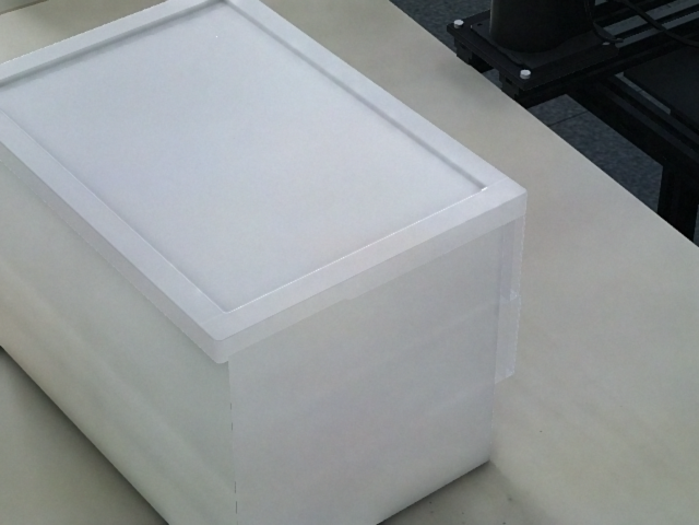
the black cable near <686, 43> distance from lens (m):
1.8
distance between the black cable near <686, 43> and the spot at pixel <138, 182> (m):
0.7
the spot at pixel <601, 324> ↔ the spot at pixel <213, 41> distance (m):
0.4
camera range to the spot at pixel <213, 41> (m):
1.4
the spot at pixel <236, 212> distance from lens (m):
1.2
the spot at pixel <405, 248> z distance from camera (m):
1.2
